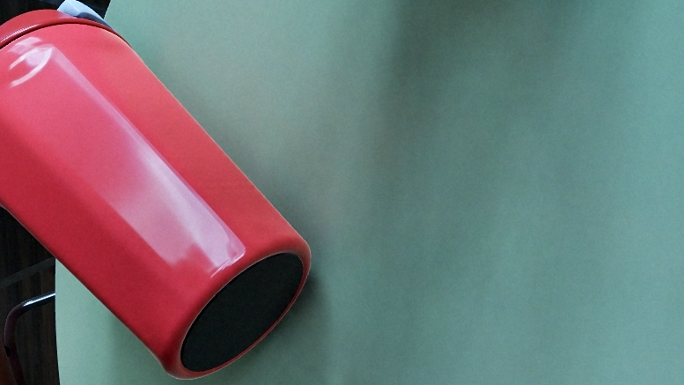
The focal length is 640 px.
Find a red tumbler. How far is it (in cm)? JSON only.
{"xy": [122, 224], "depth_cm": 20.4}
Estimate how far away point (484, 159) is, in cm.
18.9
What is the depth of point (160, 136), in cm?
21.9
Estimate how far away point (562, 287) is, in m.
0.180
